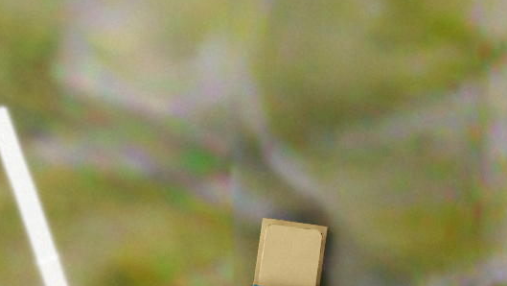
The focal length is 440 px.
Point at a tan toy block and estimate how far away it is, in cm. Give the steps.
Location: (279, 250)
Edges: (258, 251), (322, 260)
Size in the image = √((322 − 258)² + (260 − 251)²) = 65 px
Actual size ≈ 1.6 cm
Depth = focal length × actual size / size in the image = 440 × 1.6 / 65 = 10.8 cm
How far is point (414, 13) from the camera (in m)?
0.113
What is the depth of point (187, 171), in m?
0.108
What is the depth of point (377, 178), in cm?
11.0
